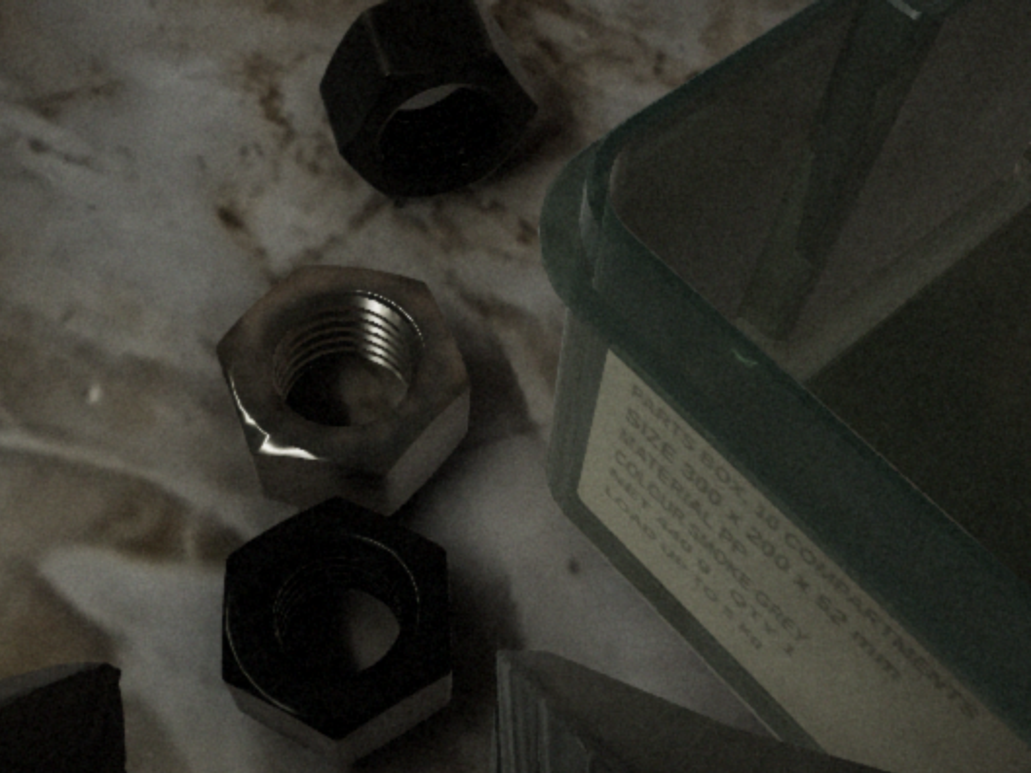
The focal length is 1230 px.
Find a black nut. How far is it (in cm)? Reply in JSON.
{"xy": [423, 684], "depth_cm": 11.0}
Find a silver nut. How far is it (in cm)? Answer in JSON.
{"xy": [312, 308], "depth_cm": 12.8}
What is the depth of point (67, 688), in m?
0.078
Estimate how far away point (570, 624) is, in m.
0.125
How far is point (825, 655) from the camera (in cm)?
9.4
